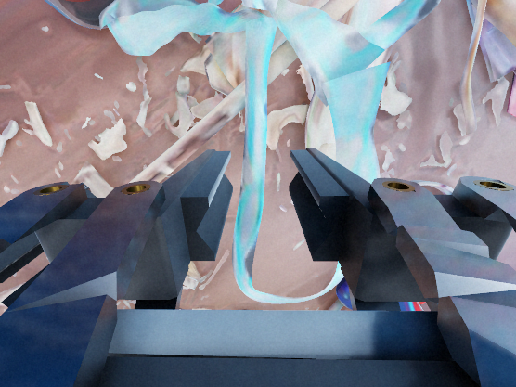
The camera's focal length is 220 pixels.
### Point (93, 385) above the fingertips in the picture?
No

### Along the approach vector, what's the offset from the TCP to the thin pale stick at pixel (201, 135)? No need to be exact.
2 cm

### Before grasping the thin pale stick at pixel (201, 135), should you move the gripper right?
No

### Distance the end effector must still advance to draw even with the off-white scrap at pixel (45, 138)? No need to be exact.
8 cm

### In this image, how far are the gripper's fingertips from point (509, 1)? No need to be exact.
22 cm

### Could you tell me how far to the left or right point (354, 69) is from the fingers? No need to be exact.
Right by 4 cm

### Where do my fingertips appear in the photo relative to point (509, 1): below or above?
Below

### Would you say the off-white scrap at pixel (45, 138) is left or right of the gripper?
Left

